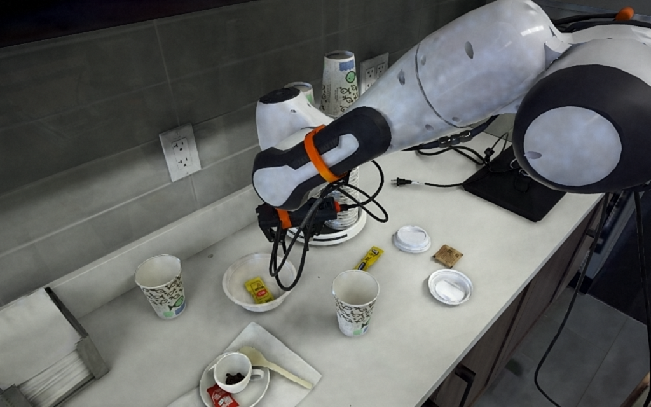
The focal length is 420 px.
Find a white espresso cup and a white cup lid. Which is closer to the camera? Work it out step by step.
White espresso cup: pixel (222, 367), depth: about 73.9 cm
White cup lid: pixel (408, 243), depth: about 101.1 cm
Comparison: 73.9 < 101.1
Closer to the camera: white espresso cup
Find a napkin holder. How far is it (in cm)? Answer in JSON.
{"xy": [96, 367], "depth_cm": 74.5}
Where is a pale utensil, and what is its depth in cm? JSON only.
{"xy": [262, 361], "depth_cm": 76.2}
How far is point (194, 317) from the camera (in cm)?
86.8
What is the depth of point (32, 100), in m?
0.657
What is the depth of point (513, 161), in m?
1.272
